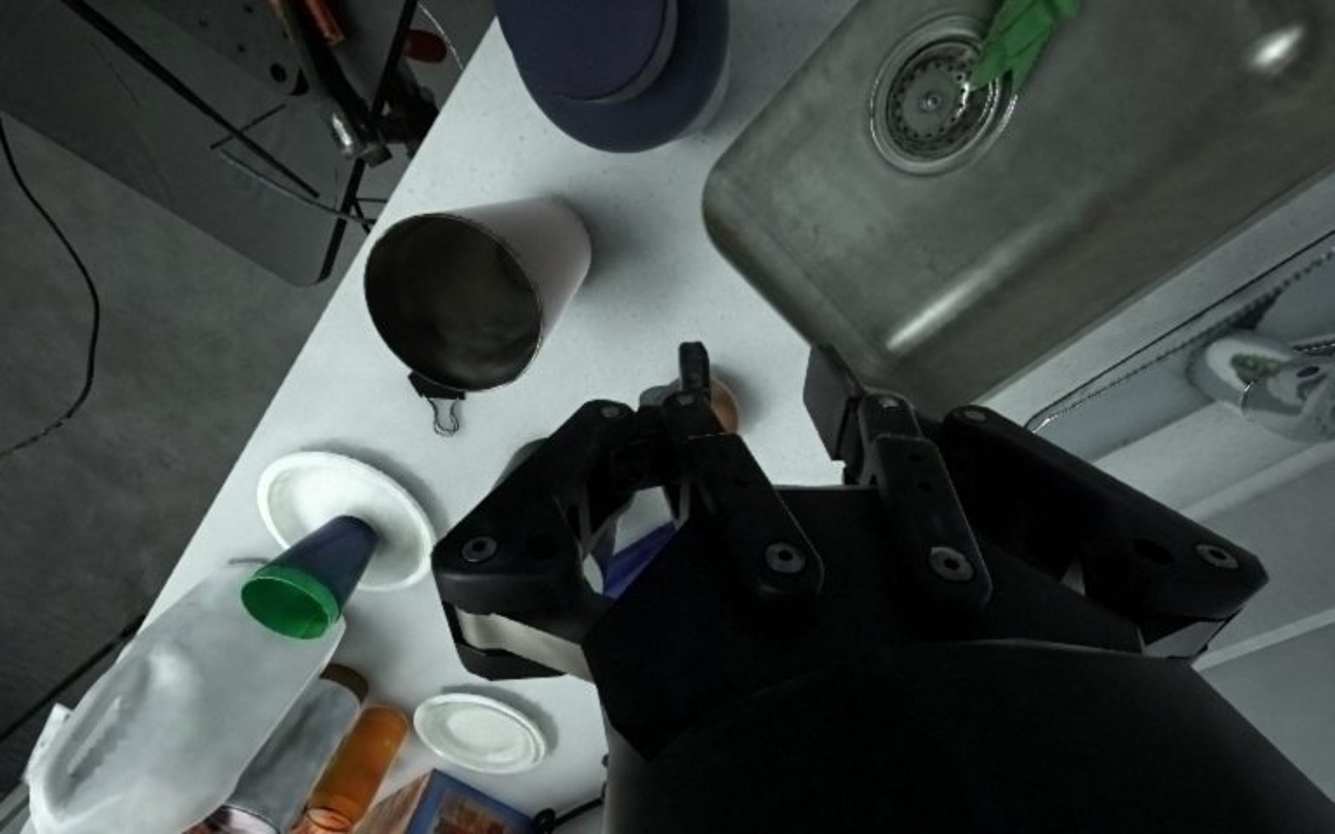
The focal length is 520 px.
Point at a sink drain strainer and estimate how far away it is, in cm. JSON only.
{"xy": [923, 113], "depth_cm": 46.3}
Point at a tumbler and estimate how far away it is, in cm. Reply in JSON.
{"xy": [447, 301], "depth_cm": 31.1}
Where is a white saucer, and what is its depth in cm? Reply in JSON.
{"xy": [510, 741], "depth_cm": 70.0}
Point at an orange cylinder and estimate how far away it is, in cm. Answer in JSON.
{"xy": [379, 747], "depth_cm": 64.6}
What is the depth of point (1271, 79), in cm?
39.3
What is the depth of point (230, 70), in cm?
36.8
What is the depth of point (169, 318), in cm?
145.2
